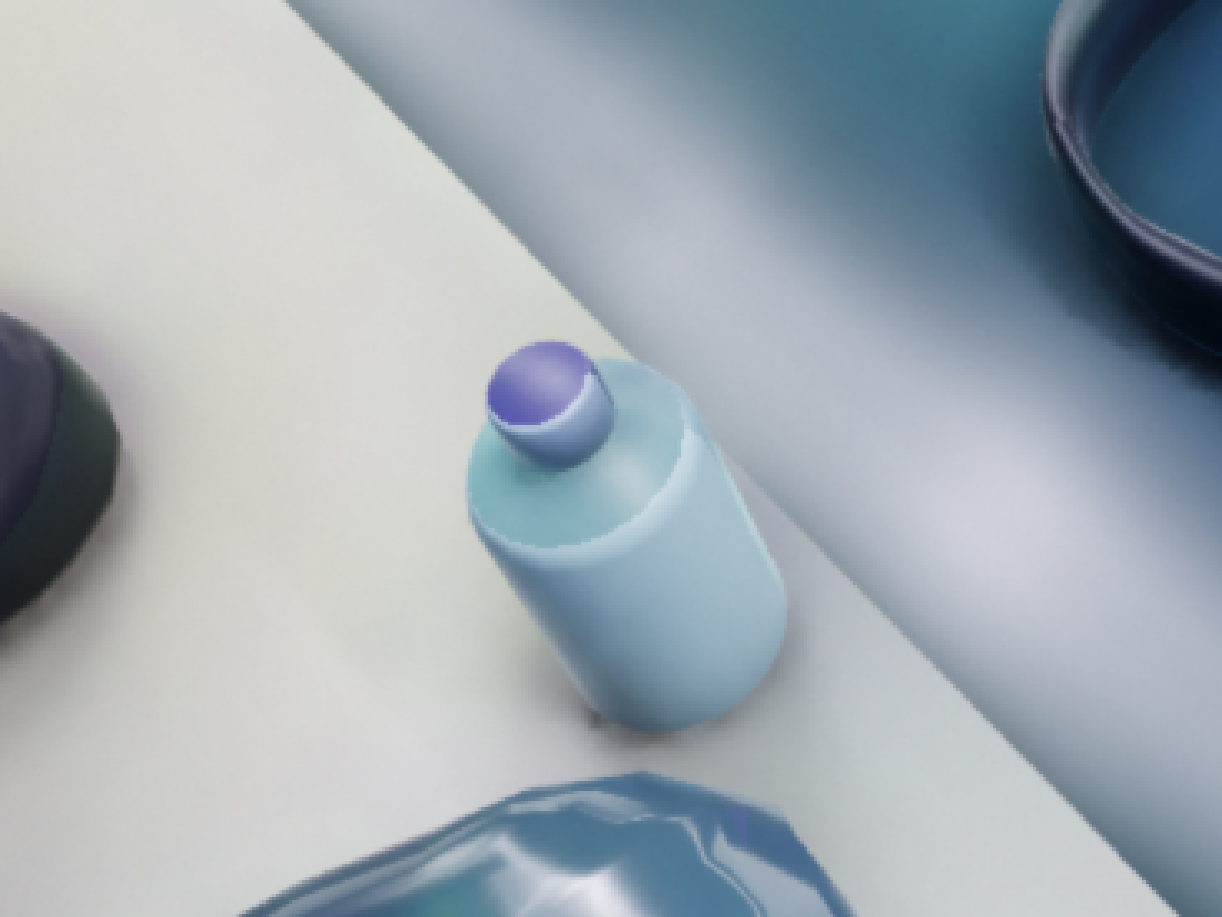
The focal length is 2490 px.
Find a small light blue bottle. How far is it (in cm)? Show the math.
Pixel: (649, 483)
Opposite edges: (518, 596), (723, 464)
Size in the image = √((723 − 518)² + (596 − 464)²) = 244 px
Real size ≈ 4.7 cm
Distance from the camera = focal length × real size / size in the image = 2490 × 4.7 / 244 = 48.0 cm
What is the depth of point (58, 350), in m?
0.581
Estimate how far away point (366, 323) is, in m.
0.608
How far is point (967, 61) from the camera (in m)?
0.636
